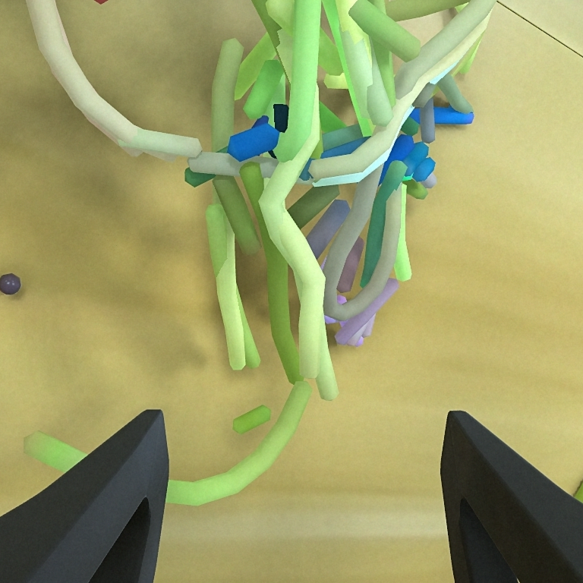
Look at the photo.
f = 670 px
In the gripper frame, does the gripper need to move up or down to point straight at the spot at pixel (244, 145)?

Up.

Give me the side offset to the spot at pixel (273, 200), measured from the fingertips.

Left 0.6 centimetres.

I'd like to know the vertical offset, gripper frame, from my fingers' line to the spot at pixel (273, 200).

Up 2.9 centimetres.

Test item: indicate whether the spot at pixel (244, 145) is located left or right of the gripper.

Left.

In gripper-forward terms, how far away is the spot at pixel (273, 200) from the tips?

3.9 centimetres.

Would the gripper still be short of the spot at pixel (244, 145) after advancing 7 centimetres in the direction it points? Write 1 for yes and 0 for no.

0

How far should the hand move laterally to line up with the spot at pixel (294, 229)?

Left 0.2 centimetres.

